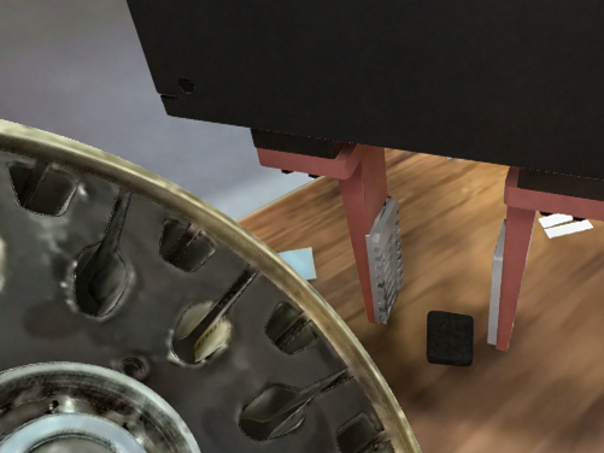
Depth estimate for the spot at (545, 170), please. Answer in inches.

Around 5.5 inches.

The spot at (183, 416) — depth? Answer in inches.

Around 4.7 inches.

Who's closer to the camera, the spot at (383, 305) or the spot at (369, 424)?

The spot at (369, 424).

distance from the spot at (302, 307) to the spot at (383, 305)? Answer in inches.

Around 2.7 inches.

Would you say the spot at (302, 307) sits under 3 inches away from the camera?

No.

